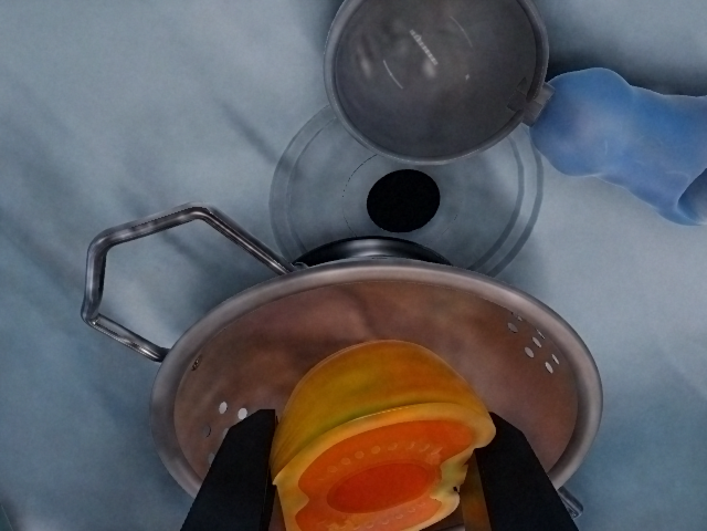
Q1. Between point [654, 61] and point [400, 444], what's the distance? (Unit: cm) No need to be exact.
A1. 9

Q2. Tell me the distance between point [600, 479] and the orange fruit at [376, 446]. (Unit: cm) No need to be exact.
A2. 10

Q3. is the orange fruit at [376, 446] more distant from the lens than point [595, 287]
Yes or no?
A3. No.

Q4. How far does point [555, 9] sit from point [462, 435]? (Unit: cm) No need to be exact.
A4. 9

